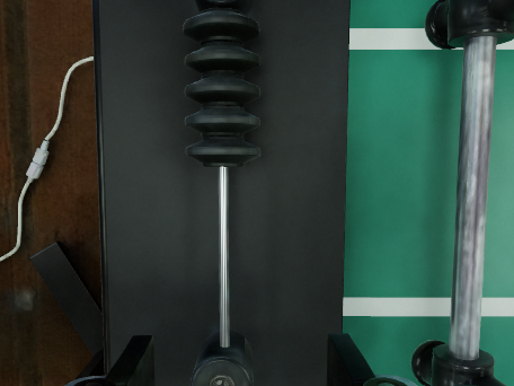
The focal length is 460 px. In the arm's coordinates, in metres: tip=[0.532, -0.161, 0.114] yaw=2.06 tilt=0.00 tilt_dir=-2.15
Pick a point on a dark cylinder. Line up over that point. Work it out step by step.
Dark cylinder: at (214, 379)
Going straight down, the gripper lands at: (242, 308)
Gap right in the picture ≈ -0.012 m
Gap up in the picture ≈ -0.020 m
Picture right, in the arm's axes = (cos(yaw), sin(yaw)) = (cos(2.06), sin(2.06)) = (-0.470, 0.883)
Picture up, in the arm's axes = (-sin(yaw), cos(yaw)) = (-0.883, -0.470)
Move = gap right * picture right + gap up * picture up = -0.012 * (-0.470, 0.883) + (-0.020) * (-0.883, -0.470) = (0.023, -0.001) m
Target = tip + move = (0.532, -0.161) + (0.023, -0.001) = (0.555, -0.162) m
Length of the move = sqrt(0.023^2 + (-0.001)^2) = 0.023 m
Lined up to begin with (within 0.02 m)? 0.023 >= 0.02, so no
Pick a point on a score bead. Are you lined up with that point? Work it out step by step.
Score bead: at (223, 117)
Going straight down, the gripper lands at: (242, 308)
Gap right in the picture ≈ -0.007 m
Gap up in the picture ≈ 0.087 m
Picture right, in the arm's axes = (cos(yaw), sin(yaw)) = (cos(2.06), sin(2.06)) = (-0.470, 0.883)
Picture up, in the arm's axes = (-sin(yaw), cos(yaw)) = (-0.883, -0.470)
Move = gap right * picture right + gap up * picture up = -0.007 * (-0.470, 0.883) + 0.087 * (-0.883, -0.470) = (-0.074, -0.047) m
Target = tip + move = (0.532, -0.161) + (-0.074, -0.047) = (0.458, -0.208) m
Length of the move = sqrt((-0.074)^2 + (-0.047)^2) = 0.088 m
Lined up (within 0.02 m)? 0.088 >= 0.02, so no
